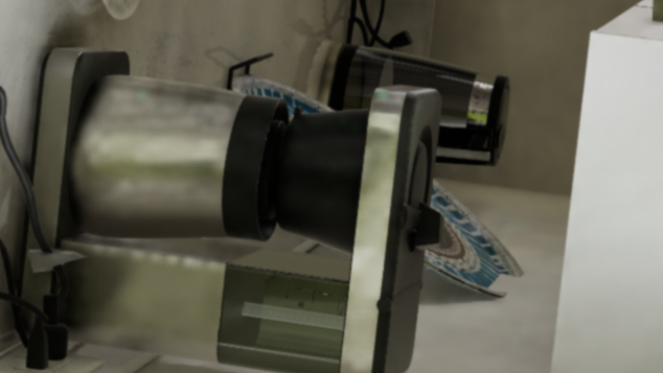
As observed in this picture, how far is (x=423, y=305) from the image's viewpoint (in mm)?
2768

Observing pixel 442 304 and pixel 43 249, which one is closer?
pixel 43 249

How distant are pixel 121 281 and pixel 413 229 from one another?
26.3cm

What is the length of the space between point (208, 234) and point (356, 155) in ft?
0.525

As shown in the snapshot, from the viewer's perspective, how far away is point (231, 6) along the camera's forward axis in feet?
9.601

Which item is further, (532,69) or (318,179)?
(532,69)

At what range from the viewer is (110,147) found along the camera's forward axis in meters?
2.211

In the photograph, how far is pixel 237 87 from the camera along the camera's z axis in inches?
115.73

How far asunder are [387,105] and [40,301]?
1.183 feet

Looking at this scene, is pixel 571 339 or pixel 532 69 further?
pixel 532 69

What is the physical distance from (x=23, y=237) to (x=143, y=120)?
0.496ft

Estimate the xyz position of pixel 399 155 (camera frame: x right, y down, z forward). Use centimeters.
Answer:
(5.9, -2.7, 215.7)

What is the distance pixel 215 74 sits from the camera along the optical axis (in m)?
2.895

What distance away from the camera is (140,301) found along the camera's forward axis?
7.266 ft

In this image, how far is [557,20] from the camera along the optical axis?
12.268 feet

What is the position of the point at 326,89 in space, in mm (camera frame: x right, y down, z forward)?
(-7, -137, 3510)

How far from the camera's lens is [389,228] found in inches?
85.16
